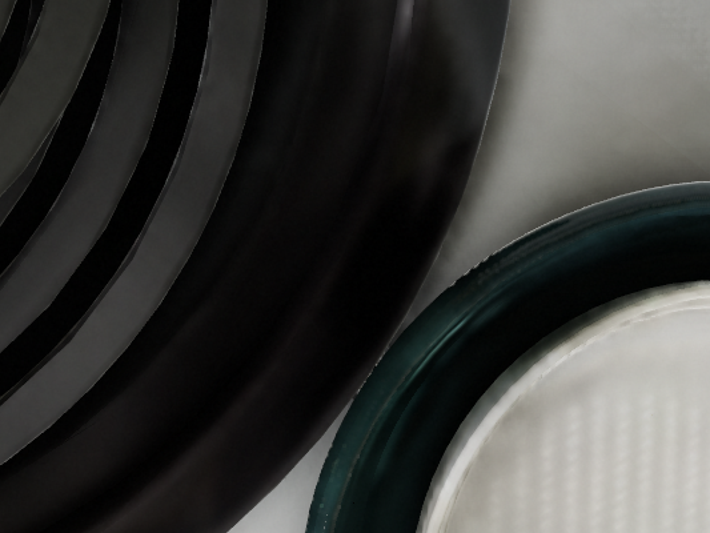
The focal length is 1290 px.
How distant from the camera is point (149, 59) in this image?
0.183 meters

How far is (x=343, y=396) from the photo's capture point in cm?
20.3

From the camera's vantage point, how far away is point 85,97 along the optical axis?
0.709 feet

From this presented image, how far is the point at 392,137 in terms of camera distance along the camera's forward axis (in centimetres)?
19.4

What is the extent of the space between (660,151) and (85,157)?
9.2 cm

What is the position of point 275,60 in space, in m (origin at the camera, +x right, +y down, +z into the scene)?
(-0.013, -0.033, 0.207)

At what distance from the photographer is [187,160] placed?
18.6 centimetres

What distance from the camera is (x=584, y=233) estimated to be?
182mm

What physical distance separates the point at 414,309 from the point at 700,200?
49 millimetres

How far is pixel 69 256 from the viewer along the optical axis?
0.606 ft

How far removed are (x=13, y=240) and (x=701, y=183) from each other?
11.1cm

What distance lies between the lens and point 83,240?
7.27 inches

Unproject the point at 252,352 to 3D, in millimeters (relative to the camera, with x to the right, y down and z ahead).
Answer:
(-16, 14, 203)

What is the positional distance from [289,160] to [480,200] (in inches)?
1.23

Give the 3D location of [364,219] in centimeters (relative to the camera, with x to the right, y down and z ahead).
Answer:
(0.1, -0.7, 19.5)

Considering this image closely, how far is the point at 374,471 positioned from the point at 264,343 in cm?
2.6

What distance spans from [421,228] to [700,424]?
54mm

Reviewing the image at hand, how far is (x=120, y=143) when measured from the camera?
0.184 m
